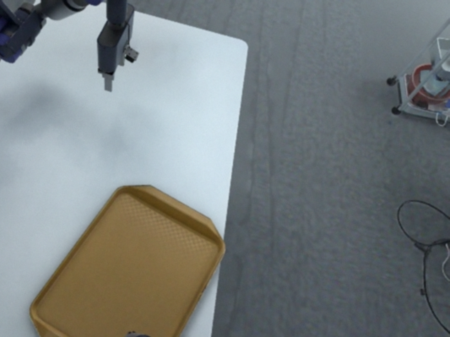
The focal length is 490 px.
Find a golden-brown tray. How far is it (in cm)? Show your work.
Position in the image: (105, 278)
Opposite edges: (72, 248), (191, 314)
Size in pixels = sqrt((191 - 72)^2 + (314 - 248)^2) = 136 px
Real size ≈ 31.2 cm
Depth = focal length * real size / size in pixels = 490 * 31.2 / 136 = 112.4 cm
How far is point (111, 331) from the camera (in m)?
1.05
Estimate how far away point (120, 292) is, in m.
1.10
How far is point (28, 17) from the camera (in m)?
1.20
